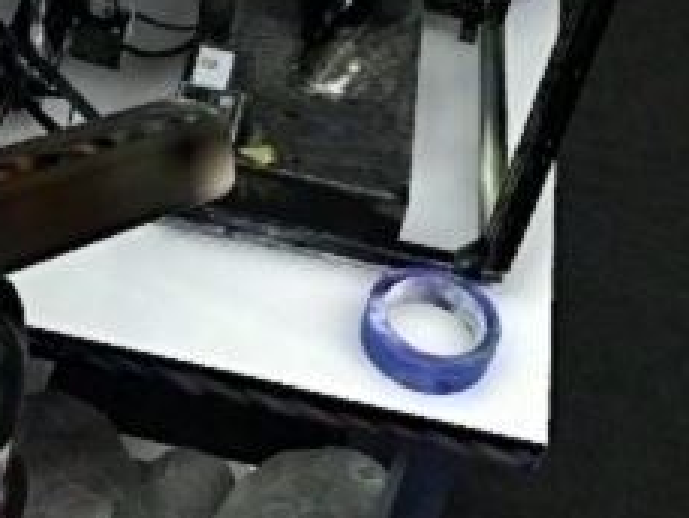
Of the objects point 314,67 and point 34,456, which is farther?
point 34,456

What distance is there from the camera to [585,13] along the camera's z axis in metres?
0.82

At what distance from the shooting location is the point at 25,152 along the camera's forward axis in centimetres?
36.9

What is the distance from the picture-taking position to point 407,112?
3.357 ft

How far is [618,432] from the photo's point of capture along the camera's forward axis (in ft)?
7.05

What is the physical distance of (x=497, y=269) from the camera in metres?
0.99

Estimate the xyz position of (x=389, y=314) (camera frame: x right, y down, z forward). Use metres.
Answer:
(0.034, 0.042, 0.962)

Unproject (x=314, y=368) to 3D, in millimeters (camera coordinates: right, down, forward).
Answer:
(-20, 77, 906)

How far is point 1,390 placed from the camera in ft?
1.24

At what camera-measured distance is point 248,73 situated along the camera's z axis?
1.01 metres

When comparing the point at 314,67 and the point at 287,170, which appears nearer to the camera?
the point at 287,170

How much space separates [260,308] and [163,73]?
0.28 metres

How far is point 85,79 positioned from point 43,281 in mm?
239

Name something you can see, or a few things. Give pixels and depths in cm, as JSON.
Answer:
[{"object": "blue tape roll", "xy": [476, 305], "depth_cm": 94.9}]

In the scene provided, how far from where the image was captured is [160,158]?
0.39 metres

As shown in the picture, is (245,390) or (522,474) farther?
(522,474)

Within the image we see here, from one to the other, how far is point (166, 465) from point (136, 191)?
85.2 cm

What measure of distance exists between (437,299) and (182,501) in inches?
14.04
